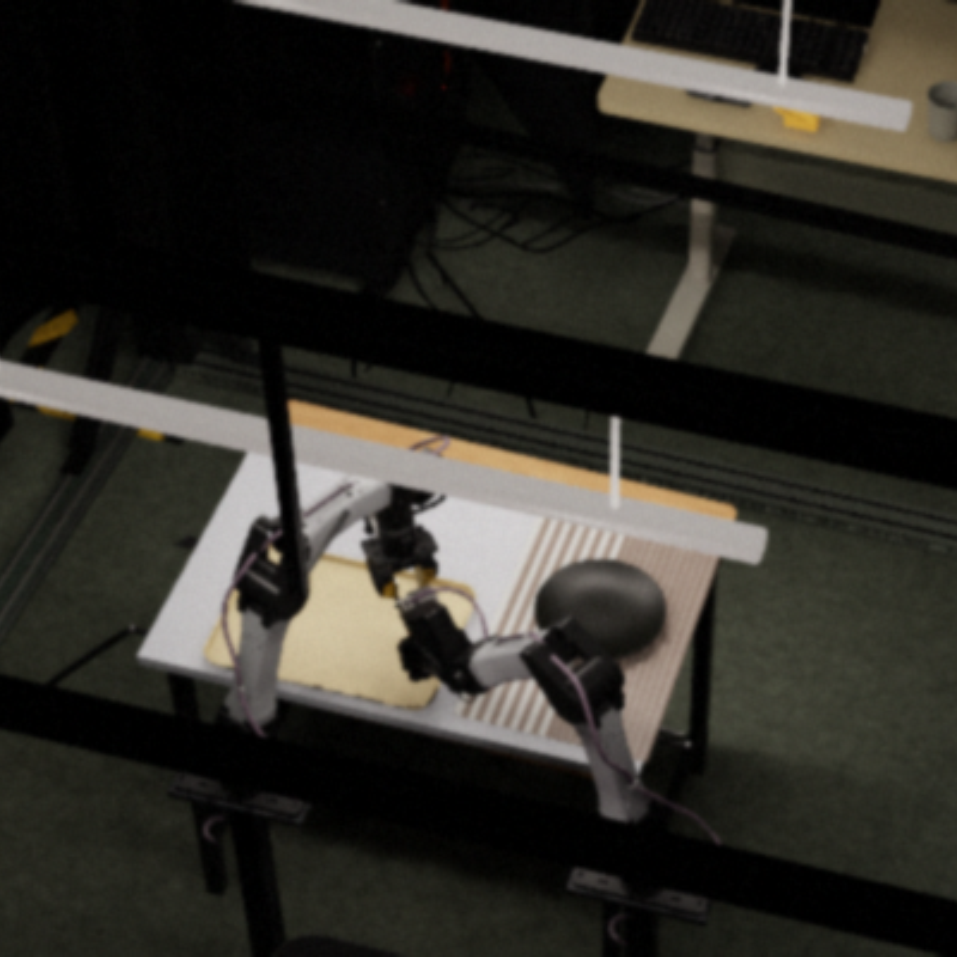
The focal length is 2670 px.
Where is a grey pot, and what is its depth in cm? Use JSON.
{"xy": [946, 104], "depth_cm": 498.8}
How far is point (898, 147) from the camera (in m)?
4.95
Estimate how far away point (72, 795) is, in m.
4.83
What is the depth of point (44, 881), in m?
4.70
